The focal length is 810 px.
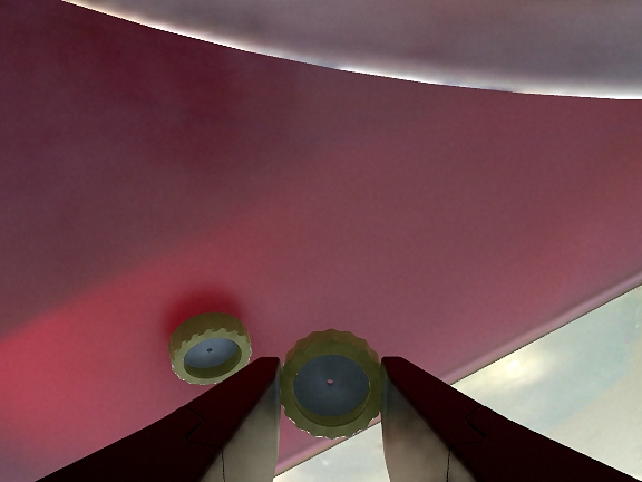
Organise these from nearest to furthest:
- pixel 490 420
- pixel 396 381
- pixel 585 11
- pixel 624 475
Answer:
pixel 585 11, pixel 624 475, pixel 490 420, pixel 396 381

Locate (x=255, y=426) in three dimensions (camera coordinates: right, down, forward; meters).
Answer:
(-0.010, 0.029, 0.125)

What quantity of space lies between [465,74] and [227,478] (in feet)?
0.205

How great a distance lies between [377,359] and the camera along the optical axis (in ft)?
0.507

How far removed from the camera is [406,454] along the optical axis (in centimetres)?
12.9

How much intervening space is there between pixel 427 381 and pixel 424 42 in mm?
76

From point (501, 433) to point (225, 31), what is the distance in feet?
0.214

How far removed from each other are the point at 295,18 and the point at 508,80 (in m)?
0.021

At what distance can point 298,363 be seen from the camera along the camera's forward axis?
153mm

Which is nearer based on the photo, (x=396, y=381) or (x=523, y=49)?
(x=523, y=49)

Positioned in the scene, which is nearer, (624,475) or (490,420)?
(624,475)

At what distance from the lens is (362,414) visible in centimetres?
15.5

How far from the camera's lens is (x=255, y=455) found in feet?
0.414

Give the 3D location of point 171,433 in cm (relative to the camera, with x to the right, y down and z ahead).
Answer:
(-2.0, 2.6, 10.8)

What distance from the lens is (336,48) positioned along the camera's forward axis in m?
0.075

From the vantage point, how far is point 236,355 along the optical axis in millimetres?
210

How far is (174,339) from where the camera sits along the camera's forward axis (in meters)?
0.201
